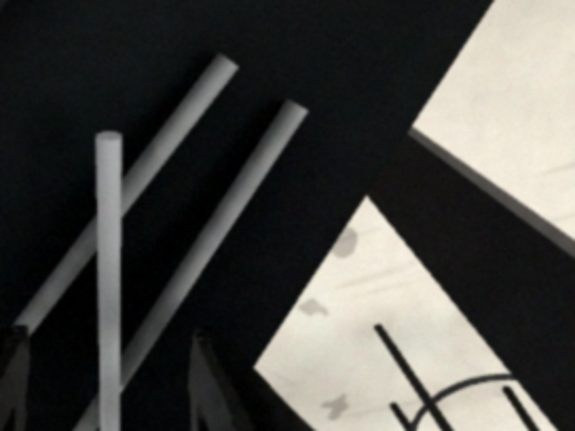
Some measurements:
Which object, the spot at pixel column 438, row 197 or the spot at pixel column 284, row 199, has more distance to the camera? spot at pixel column 438, row 197
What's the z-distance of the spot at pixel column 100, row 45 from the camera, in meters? 0.079
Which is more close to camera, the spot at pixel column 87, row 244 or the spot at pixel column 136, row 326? spot at pixel column 87, row 244
